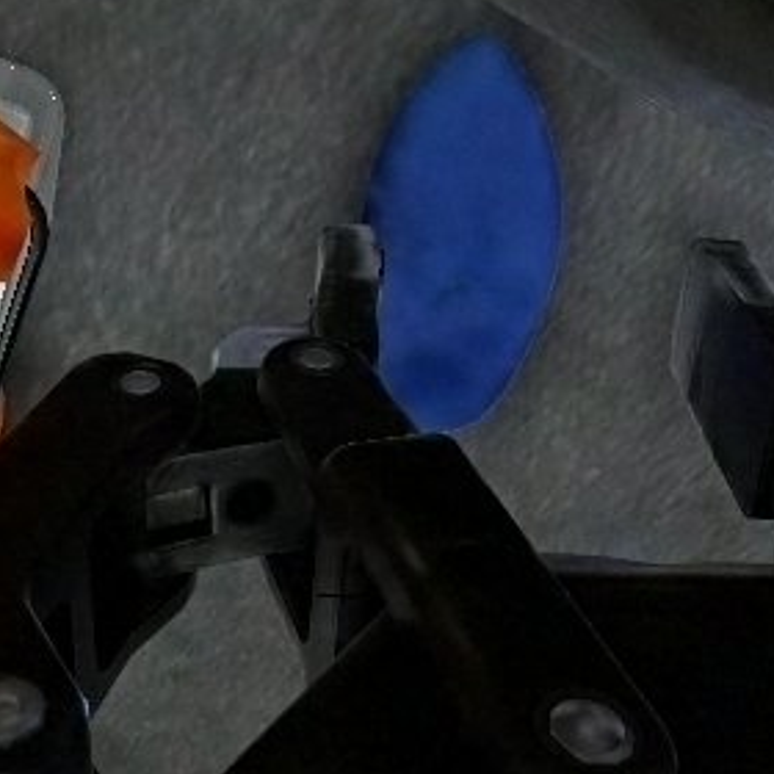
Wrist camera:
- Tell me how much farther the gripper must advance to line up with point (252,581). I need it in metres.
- 0.019 metres
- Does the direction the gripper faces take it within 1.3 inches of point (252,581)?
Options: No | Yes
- No
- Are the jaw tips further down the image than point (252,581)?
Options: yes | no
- no
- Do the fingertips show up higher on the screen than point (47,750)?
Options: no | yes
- yes
